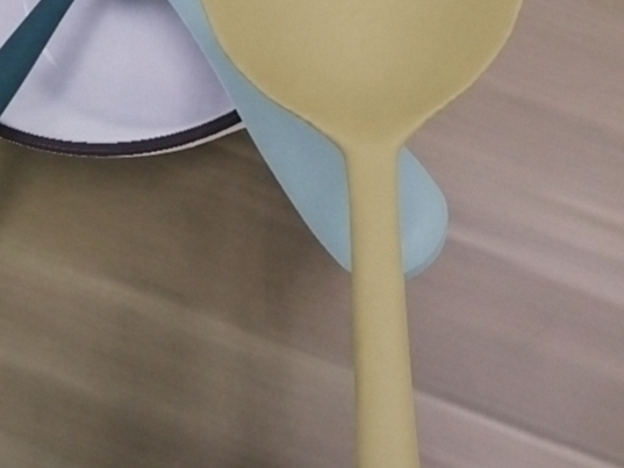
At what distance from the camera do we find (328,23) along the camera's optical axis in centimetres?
12.4

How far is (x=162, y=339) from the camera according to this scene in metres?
0.251

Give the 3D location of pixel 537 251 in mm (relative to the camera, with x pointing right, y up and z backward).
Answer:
(57, -4, -250)

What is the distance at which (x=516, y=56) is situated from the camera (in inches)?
10.04

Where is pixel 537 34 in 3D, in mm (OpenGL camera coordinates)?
(59, 53, -255)

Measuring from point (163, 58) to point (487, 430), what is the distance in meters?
0.125

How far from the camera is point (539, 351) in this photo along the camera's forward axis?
0.247 m

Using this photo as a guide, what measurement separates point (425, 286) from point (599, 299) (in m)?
0.044

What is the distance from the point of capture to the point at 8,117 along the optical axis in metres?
0.205

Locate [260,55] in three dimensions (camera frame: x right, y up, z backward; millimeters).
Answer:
(-6, 22, -121)

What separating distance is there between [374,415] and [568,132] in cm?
16.6

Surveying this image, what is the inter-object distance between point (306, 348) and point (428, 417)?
0.035 m

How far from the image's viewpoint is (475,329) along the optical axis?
0.814 feet

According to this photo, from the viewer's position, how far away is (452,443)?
246mm

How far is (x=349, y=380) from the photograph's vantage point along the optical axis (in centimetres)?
24.8

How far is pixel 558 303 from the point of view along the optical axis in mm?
248
